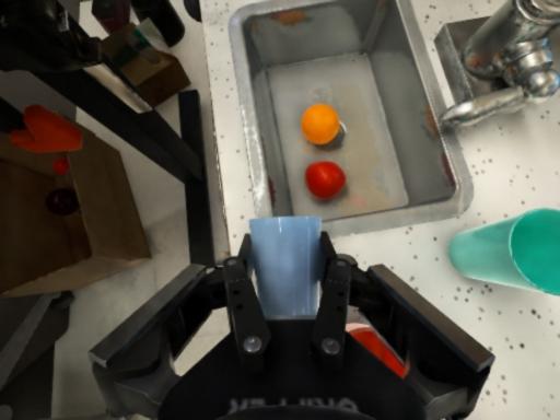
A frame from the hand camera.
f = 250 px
- the red toy tomato width: 4.3 cm
- required jaw opening for the orange fruit: 4.0 cm
- more remote of the faucet handle and the orange fruit: The orange fruit
- the red toy tomato/the teal cup at pixel (534,261) closer to camera: The teal cup
